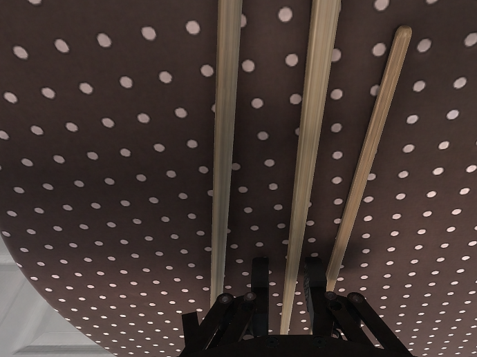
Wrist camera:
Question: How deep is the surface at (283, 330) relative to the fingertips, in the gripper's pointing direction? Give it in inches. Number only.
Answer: 1.0

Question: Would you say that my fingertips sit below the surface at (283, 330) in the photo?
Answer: no

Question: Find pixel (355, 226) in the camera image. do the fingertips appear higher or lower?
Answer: lower

